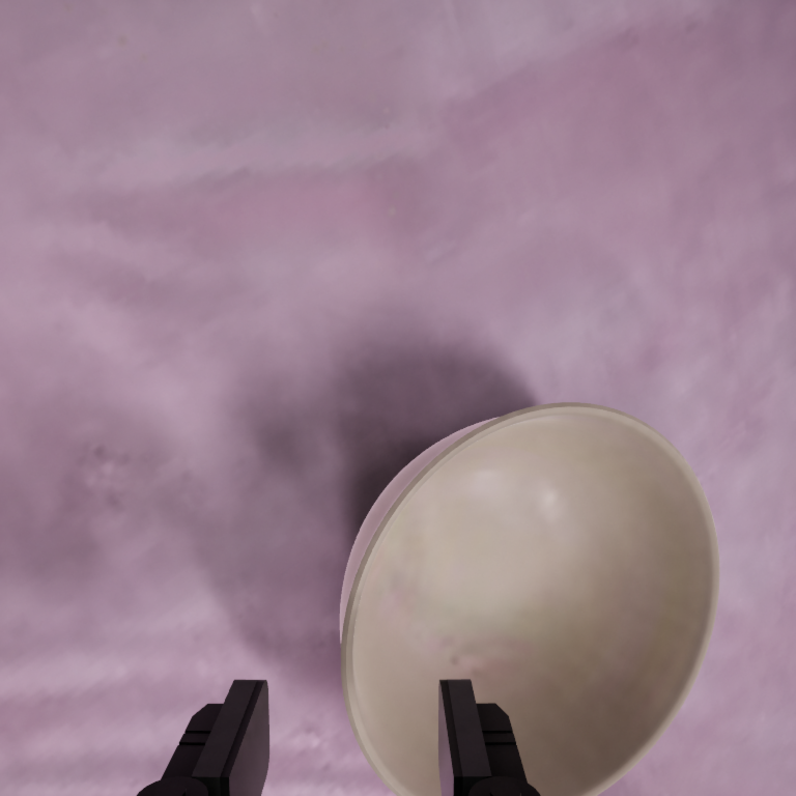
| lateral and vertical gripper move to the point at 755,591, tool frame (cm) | 15.3 right and 2.9 down |
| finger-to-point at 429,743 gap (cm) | 7.0 |
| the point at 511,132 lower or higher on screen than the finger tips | higher |
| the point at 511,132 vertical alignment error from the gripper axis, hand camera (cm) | 14.0 up |
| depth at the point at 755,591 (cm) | 32.2 |
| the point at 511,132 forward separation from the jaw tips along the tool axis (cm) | 9.9 |
